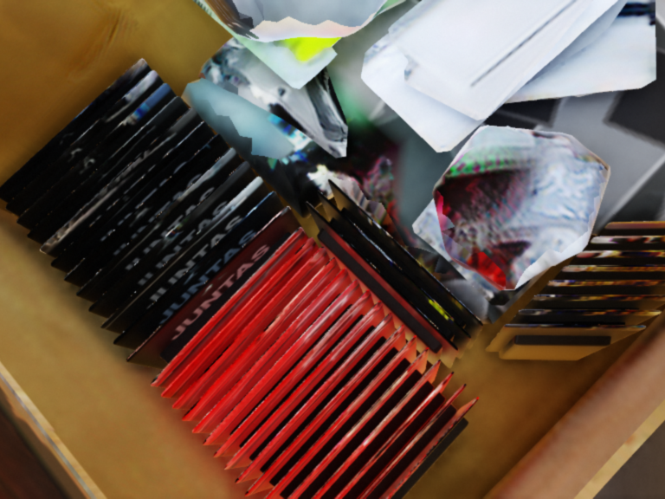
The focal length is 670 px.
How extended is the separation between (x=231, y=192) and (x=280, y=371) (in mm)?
126

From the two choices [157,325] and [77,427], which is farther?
[157,325]

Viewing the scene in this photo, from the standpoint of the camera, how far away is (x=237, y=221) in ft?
1.51

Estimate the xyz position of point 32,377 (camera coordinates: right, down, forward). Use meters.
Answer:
(-0.140, 0.060, 0.306)

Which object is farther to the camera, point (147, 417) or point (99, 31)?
point (99, 31)

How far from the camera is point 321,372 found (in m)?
0.41

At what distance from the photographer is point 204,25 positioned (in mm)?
516

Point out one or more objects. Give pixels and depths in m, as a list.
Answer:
- crumpled packet (544, 185): 0.357 m

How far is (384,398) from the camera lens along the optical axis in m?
0.39

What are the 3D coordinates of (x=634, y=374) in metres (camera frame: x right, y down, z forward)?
(0.156, 0.065, 0.353)

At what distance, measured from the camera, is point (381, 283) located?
0.44m

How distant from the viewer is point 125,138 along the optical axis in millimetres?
472

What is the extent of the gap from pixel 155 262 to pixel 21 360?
0.14 m

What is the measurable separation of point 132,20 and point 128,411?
0.870 ft

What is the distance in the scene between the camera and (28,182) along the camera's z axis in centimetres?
47.5

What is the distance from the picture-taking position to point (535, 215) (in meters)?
0.35

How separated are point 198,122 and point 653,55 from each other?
0.983ft
